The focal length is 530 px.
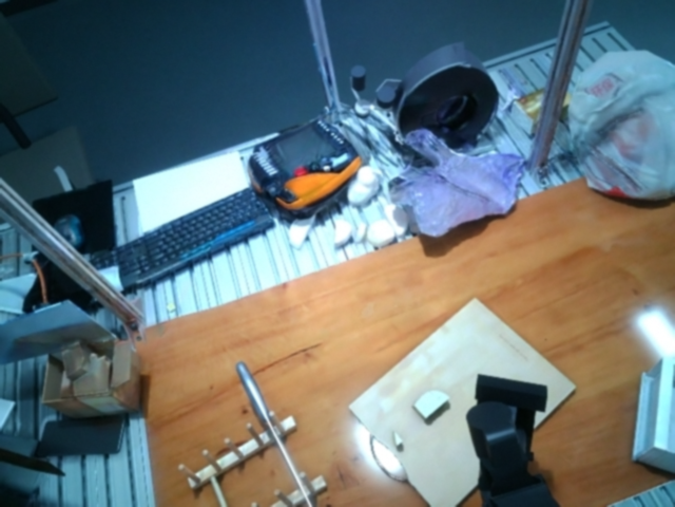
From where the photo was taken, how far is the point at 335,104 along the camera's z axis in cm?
133.9

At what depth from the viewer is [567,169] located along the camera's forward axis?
1.209 metres

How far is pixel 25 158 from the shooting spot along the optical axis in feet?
6.246

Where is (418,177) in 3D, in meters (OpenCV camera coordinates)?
(0.165, -0.154, 1.088)

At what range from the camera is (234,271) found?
1.203m

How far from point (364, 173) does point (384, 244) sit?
163 mm

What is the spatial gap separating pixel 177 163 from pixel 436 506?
1982 millimetres

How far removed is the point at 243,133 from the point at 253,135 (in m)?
0.056

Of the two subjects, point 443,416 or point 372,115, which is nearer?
point 443,416

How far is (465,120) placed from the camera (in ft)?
3.968

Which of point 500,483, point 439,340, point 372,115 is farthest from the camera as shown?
point 372,115

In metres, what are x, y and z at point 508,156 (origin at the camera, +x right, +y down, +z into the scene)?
(0.383, -0.216, 1.188)

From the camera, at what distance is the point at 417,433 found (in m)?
0.933

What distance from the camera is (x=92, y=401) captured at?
979 mm

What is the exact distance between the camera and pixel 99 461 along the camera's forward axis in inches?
39.61

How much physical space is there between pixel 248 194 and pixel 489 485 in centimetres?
84.5
